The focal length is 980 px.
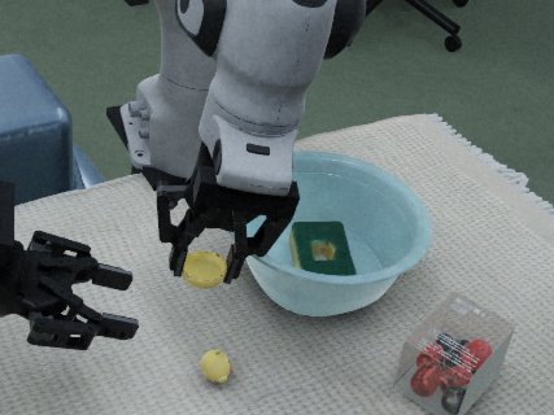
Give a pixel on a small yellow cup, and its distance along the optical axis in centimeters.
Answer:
(213, 265), 103.0 centimeters

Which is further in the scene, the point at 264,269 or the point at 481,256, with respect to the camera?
the point at 481,256

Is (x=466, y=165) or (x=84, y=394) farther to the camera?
(x=466, y=165)

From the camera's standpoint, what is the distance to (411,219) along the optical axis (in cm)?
122.7

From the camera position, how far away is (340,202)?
131.1 cm

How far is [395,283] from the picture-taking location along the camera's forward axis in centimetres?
124.9

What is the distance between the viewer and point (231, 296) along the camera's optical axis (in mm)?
1196

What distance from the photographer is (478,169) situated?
58.07 inches

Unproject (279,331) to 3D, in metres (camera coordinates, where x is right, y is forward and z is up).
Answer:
(0.003, 1.157, -0.146)

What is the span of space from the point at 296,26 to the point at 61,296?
13.37 inches

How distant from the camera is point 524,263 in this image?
130.7 cm

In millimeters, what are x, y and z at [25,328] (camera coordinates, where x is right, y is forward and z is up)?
(-286, 1117, -138)

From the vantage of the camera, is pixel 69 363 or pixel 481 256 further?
pixel 481 256

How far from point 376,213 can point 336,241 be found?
3.11 inches

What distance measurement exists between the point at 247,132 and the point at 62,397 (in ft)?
1.253

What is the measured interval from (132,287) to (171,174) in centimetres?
22.3

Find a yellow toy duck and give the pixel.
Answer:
[213,358]

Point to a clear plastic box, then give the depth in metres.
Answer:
(461, 367), 1.030 metres

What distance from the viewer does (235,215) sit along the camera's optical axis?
0.947 m

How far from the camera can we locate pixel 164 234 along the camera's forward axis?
3.154 feet
